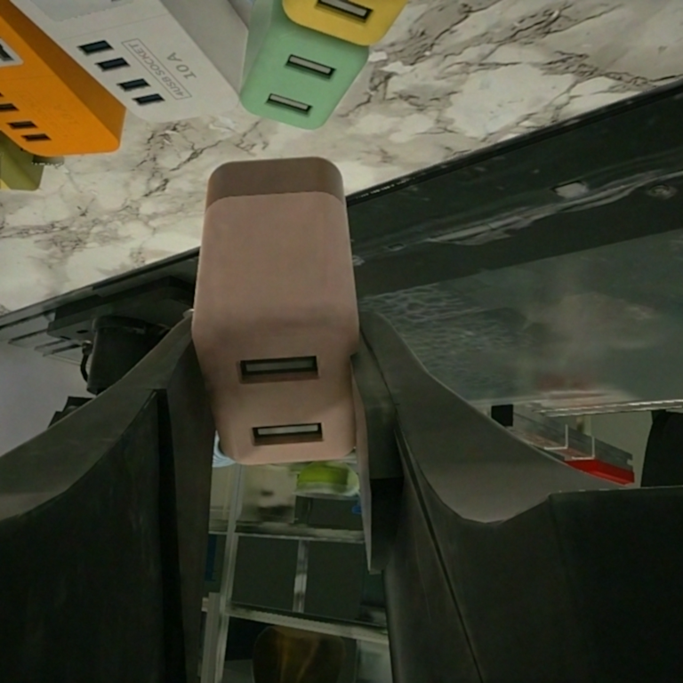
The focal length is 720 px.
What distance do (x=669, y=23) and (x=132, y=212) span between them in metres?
0.316

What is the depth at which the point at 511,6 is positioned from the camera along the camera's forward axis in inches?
10.29

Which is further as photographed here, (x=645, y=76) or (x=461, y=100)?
(x=461, y=100)

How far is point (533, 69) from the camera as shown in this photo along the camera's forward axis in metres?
0.293

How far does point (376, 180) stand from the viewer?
389 mm

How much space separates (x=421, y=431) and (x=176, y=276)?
1.590 ft

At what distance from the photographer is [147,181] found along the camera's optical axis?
412 mm

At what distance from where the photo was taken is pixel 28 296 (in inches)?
24.86

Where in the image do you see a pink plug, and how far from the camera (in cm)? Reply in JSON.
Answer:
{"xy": [283, 386], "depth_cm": 12.0}

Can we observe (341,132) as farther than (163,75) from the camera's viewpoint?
Yes

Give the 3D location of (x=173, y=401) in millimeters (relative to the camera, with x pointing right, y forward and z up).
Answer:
(-25, 107, -9)

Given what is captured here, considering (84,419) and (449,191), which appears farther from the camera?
(449,191)

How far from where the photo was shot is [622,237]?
0.426m

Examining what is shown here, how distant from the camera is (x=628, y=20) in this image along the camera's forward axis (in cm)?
26.4

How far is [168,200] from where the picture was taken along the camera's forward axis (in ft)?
1.417

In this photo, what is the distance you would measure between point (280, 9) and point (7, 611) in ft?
0.517

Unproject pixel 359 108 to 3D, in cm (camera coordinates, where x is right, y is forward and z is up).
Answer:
(0.8, 32.8, 10.7)

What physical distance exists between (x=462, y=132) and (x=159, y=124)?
14.8 centimetres
